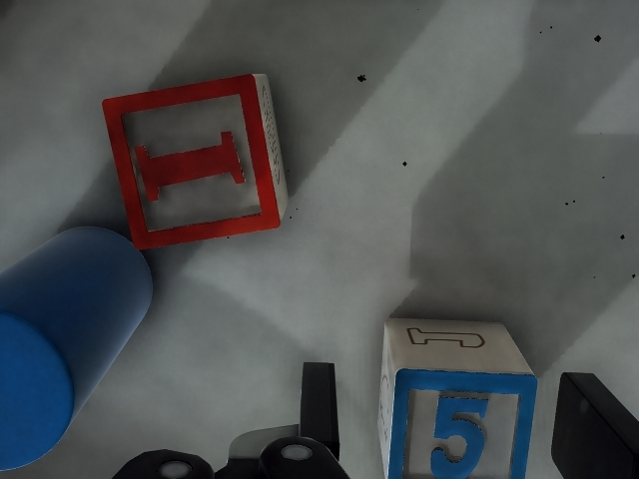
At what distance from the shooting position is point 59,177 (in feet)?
0.561

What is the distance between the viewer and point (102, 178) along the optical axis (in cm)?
17.1

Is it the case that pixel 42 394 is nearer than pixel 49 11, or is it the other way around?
pixel 42 394

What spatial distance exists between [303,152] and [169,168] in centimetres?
3.9

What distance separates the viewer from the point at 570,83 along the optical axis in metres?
0.167

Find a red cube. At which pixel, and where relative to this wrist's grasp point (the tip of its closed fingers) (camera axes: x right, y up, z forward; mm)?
[203,159], offset (-50, 53, -26)

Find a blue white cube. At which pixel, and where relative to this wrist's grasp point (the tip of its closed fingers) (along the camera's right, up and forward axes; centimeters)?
(479,393), offset (0.6, 0.5, -1.3)

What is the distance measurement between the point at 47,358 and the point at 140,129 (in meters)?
0.047

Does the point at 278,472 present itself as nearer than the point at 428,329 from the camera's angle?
Yes

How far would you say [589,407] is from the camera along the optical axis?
0.145m

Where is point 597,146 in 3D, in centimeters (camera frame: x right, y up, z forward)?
(6.5, 2.2, 17.0)

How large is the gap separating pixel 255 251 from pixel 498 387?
64 millimetres

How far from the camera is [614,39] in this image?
6.48 inches

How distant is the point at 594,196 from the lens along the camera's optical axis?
0.173 m

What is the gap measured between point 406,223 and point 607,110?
0.052 m

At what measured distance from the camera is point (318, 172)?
17.1 cm

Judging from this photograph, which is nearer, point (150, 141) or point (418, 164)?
point (150, 141)

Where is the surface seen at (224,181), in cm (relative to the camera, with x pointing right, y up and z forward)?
(-1.9, 1.1, 14.2)

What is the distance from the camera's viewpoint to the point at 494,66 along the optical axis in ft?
0.544
